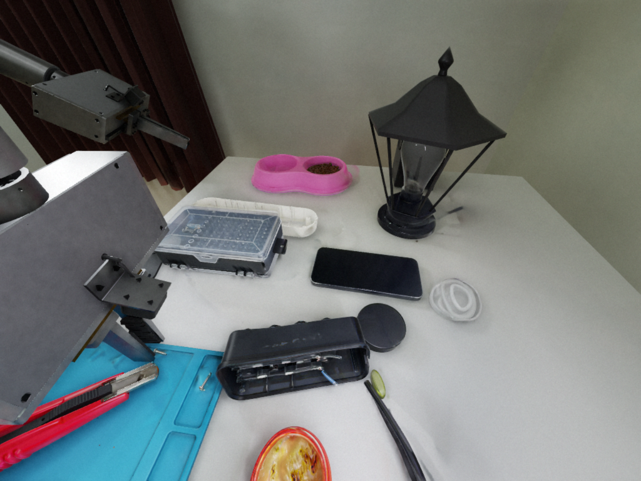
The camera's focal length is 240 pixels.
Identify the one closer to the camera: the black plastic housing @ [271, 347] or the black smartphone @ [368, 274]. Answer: The black plastic housing
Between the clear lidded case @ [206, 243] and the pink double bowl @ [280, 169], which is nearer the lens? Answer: The clear lidded case
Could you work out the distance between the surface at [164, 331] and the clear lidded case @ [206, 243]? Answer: 11.0 centimeters
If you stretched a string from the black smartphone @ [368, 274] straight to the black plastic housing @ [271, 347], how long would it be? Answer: 16.9 centimeters
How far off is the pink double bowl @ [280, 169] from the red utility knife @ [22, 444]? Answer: 52.5 centimeters
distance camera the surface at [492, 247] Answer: 38.6 centimeters
